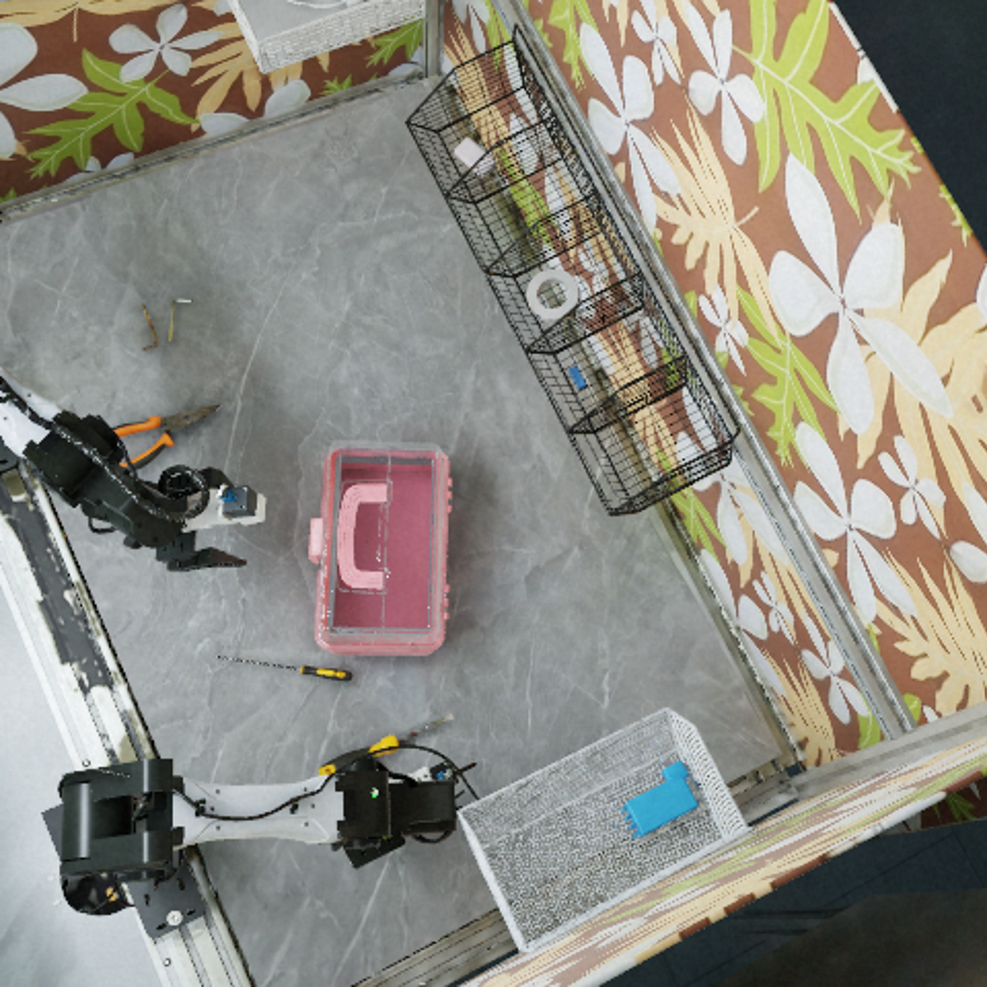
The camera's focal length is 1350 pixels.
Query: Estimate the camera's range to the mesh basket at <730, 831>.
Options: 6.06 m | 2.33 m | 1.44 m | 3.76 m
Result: 1.44 m
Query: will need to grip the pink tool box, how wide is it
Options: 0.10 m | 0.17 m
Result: 0.17 m
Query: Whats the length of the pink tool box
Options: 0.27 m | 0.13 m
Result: 0.27 m
